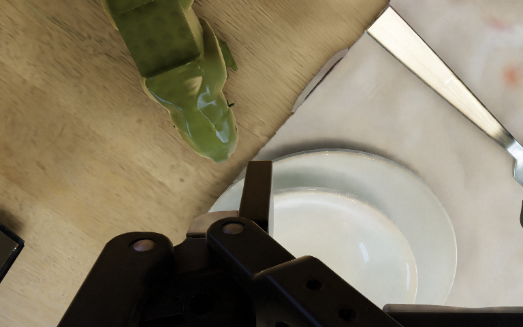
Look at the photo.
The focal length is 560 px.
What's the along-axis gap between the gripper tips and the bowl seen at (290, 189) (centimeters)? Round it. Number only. 12
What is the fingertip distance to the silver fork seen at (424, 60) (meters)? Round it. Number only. 0.17
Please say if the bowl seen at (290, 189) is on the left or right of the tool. left
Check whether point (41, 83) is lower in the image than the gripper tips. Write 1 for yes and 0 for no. 0
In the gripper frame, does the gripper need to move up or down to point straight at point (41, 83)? down
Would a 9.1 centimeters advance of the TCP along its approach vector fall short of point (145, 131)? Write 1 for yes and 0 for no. 1
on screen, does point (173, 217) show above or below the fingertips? below
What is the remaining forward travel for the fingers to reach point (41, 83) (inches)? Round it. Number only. 6
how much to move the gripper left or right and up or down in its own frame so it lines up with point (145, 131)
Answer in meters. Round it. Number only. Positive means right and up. -0.12, -0.05
